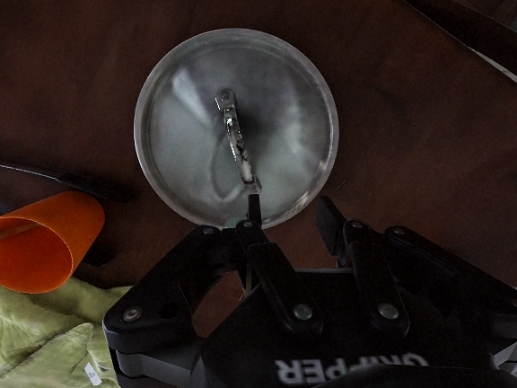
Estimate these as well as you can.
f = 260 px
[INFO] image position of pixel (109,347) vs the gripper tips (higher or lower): Lower
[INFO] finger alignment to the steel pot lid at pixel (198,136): Left: 0.069 m / up: 0.029 m
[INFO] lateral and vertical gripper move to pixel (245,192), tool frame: Left: 0.027 m / down: 0.029 m
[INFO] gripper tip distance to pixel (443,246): 0.310 m
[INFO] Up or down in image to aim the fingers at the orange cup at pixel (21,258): Down
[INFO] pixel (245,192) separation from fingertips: 0.099 m
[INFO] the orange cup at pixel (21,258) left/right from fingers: Left: 0.242 m
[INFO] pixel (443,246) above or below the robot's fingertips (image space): Below
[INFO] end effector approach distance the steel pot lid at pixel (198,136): 0.090 m
